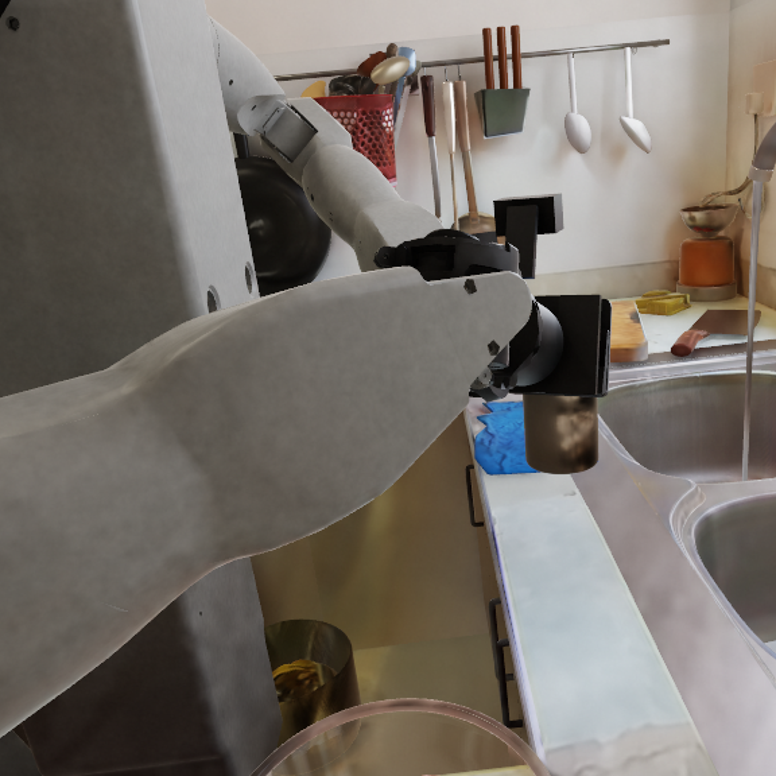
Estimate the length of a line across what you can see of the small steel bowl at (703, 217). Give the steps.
Real size: about 9.2 cm
Edge pixels: (683, 220), (734, 220)
Size in pixels = 734 - 683 = 51 px
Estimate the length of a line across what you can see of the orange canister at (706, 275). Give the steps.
Real size: about 12.2 cm
Edge pixels: (706, 237), (706, 301)
Size in pixels = 301 - 237 = 64 px
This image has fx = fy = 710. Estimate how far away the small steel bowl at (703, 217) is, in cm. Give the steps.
Depth = focal length * real size / size in pixels = 710 * 9.2 / 51 = 128.1 cm
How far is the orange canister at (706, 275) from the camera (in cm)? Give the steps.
Depth = focal length * real size / size in pixels = 710 * 12.2 / 64 = 135.3 cm
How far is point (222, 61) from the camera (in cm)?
82.7
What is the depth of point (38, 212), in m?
0.459
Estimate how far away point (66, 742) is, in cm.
58.7
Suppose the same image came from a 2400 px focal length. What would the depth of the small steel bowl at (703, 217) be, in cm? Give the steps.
Depth = focal length * real size / size in pixels = 2400 * 9.2 / 51 = 432.9 cm
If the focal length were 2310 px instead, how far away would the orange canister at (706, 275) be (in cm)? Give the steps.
Depth = focal length * real size / size in pixels = 2310 * 12.2 / 64 = 440.3 cm
